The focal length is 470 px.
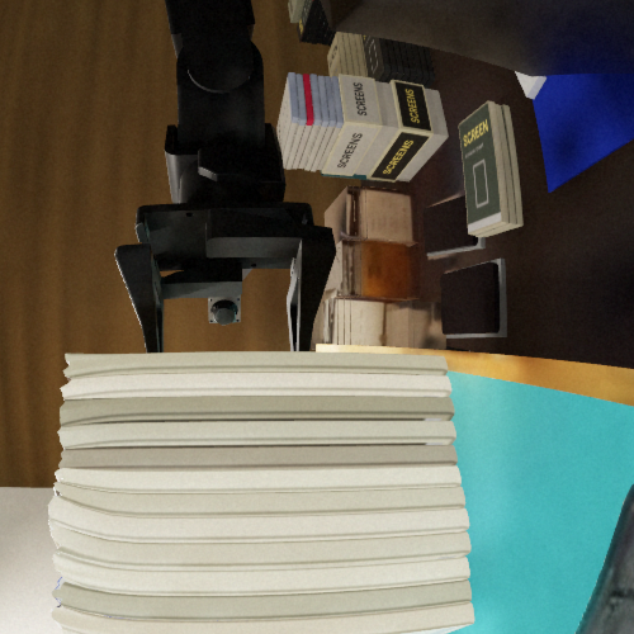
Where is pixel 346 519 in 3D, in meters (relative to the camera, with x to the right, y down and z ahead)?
(0.013, 0.074, 0.164)

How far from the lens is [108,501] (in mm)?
150

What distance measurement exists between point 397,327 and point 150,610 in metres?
0.69

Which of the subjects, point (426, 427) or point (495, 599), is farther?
point (426, 427)

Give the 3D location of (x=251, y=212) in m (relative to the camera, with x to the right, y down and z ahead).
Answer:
(-0.035, -0.060, 0.267)

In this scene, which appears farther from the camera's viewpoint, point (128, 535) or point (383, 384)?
point (383, 384)

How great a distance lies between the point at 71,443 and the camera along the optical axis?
160 mm

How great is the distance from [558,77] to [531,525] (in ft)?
1.62

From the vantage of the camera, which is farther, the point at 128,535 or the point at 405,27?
the point at 405,27

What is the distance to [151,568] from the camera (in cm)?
14.3

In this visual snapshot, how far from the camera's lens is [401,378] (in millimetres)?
199

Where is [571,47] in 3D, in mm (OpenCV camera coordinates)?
(197, -214, 293)

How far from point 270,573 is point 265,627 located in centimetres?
2.0

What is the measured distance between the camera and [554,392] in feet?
0.44

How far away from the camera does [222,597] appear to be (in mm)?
142

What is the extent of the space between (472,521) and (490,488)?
0.062 ft

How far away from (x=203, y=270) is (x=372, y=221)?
57.1 centimetres

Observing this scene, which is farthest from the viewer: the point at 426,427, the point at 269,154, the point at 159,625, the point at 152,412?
the point at 269,154

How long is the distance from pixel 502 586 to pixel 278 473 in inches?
3.74

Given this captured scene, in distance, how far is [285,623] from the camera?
0.14m

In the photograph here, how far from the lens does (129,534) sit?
14.4cm

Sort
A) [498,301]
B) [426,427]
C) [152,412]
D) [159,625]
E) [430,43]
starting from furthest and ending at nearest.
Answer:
[498,301] > [430,43] > [426,427] > [152,412] > [159,625]

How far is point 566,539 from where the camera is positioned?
0.12 meters
